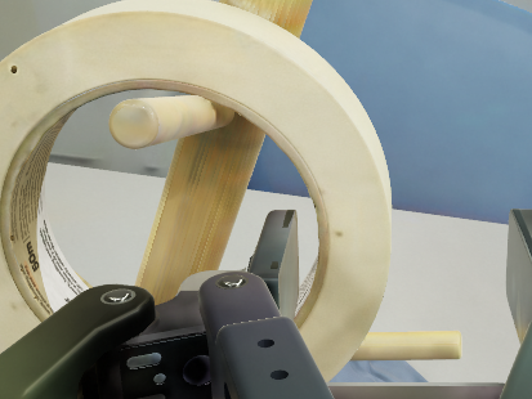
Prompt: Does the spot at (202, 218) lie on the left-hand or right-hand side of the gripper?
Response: left

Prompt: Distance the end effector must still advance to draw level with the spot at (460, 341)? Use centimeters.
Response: 5.5 centimeters

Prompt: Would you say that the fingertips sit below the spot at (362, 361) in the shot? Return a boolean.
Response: false

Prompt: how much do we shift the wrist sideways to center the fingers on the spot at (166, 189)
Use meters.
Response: left by 0.067 meters

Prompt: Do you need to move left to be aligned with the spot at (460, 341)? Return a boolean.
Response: false

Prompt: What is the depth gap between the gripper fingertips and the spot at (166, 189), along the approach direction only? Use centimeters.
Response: 5.2 centimeters

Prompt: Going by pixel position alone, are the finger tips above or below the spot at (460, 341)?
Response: above

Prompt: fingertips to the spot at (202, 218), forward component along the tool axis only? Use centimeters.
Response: 4.7 centimeters

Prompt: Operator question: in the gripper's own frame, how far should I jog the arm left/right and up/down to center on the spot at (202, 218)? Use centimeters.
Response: left by 5.6 centimeters, then down by 1.1 centimeters

